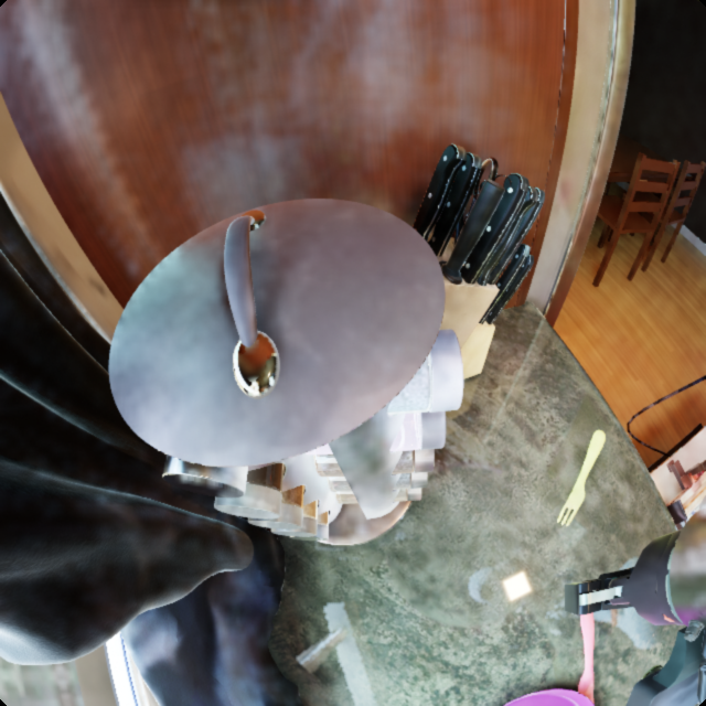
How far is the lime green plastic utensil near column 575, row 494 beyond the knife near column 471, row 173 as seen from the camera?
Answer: about 7.3 centimetres
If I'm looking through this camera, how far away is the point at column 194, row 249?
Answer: about 18.7 centimetres
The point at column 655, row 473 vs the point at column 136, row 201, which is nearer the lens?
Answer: the point at column 136, row 201
